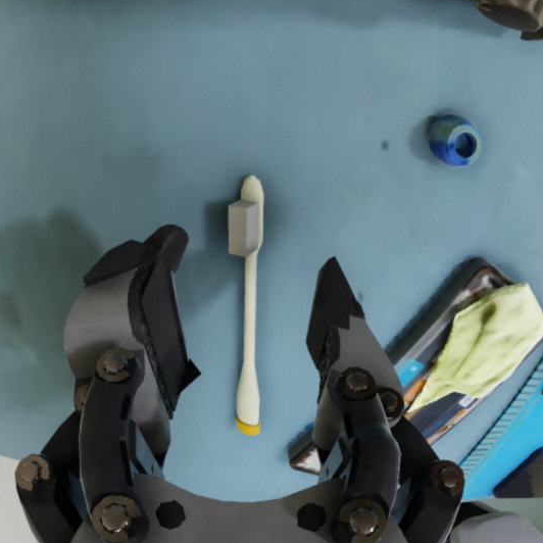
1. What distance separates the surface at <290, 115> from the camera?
Approximately 0.142 meters.
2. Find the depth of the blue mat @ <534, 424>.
I'd estimate 0.241 meters.
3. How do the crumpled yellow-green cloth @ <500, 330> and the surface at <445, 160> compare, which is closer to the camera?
The surface at <445, 160> is the nearer one.
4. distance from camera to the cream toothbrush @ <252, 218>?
The camera is 0.149 meters from the cream toothbrush @ <252, 218>.
